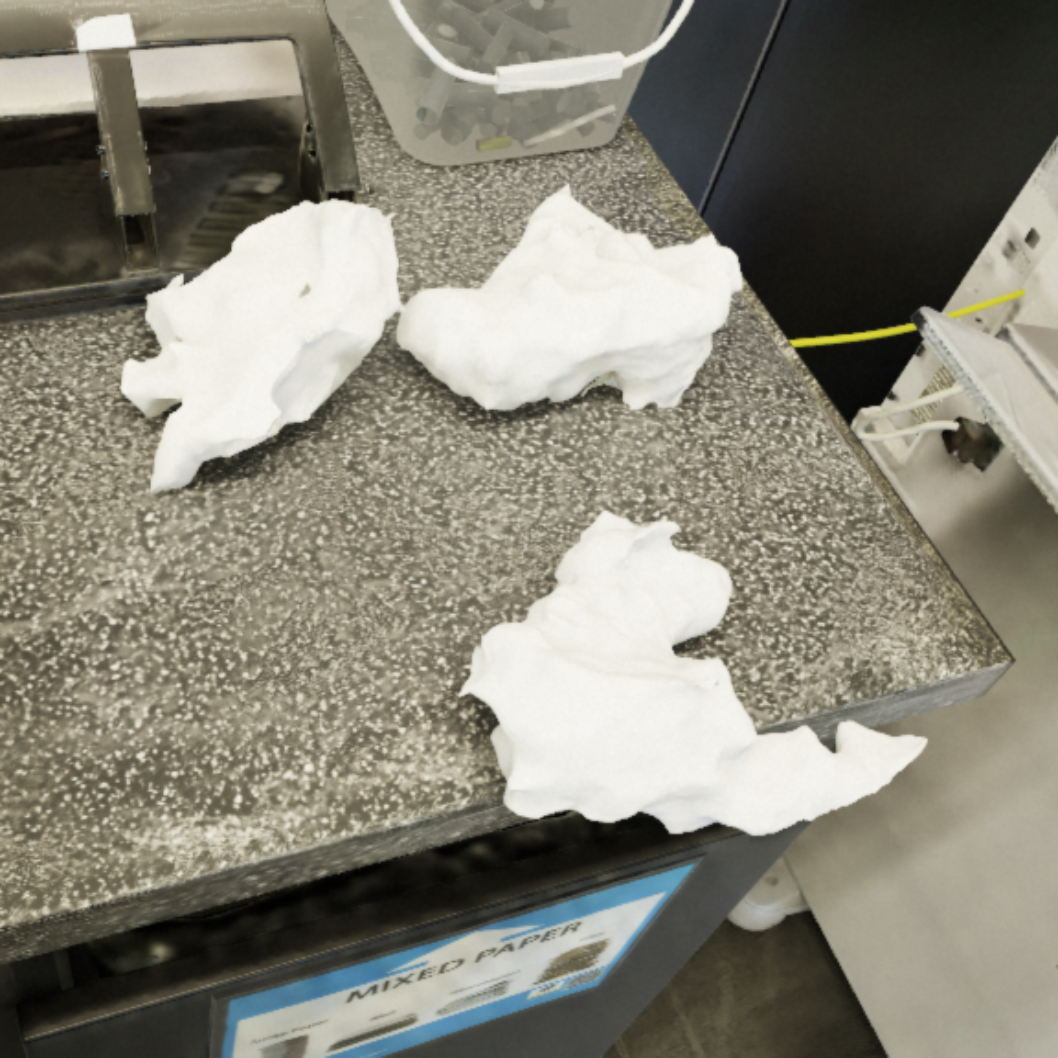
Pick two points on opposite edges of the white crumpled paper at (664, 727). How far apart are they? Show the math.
Actual span: about 13.2 cm
Edge pixels: (529, 612), (782, 828)
Span in the image = sqrt((782 - 529)^2 + (828 - 612)^2) = 333 px
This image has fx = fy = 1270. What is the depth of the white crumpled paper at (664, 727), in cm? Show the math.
Depth = focal length * actual span / span in the image = 1270 * 13.2 / 333 = 50.3 cm
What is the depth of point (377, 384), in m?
0.652
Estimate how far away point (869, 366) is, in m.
1.563
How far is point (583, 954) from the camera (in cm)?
81.8
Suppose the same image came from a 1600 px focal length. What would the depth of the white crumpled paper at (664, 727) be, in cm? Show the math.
Depth = focal length * actual span / span in the image = 1600 * 13.2 / 333 = 63.4 cm
